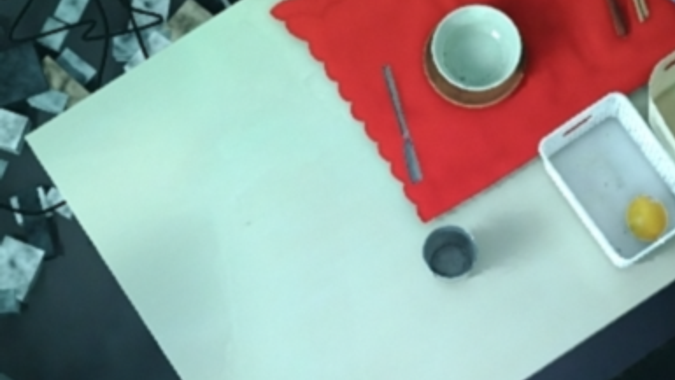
**Edge to edge, how wide is the light green bowl?**
About 0.4 ft.

**What distance separates the white basket at column 581, row 163 from the light green bowl at column 463, row 48?**
About 0.8 ft.

**For the log: distance between the silver metal cup at column 456, row 244 and the table knife at column 407, row 149?**
About 0.5 ft.

**How far off is the silver metal cup from whoever took this picture?**
About 9.7 ft.

